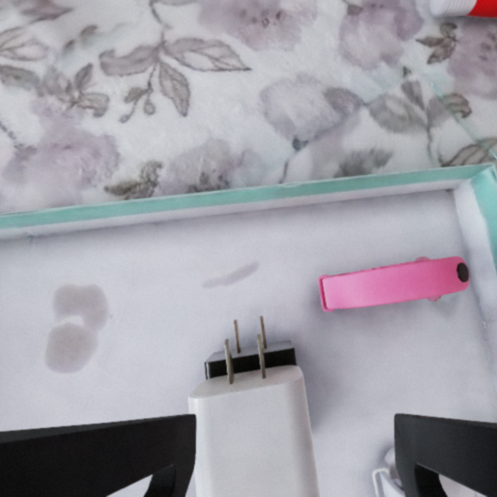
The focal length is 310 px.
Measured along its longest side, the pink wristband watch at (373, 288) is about 69 mm.
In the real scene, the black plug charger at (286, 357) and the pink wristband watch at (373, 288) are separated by 49 mm, point to point.
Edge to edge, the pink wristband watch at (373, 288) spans 16 mm.
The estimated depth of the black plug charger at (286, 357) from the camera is 136 mm.
